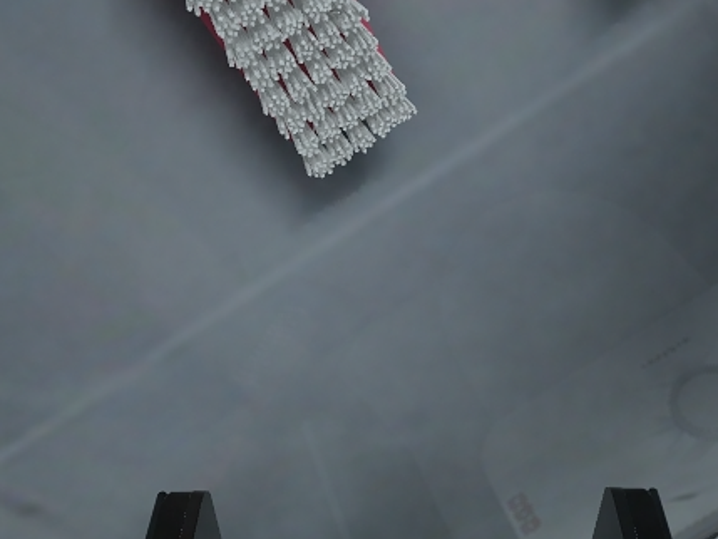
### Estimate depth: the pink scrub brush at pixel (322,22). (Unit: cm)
around 18.3 cm

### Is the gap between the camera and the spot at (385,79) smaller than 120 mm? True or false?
false

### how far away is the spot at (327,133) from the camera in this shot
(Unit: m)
around 0.199 m

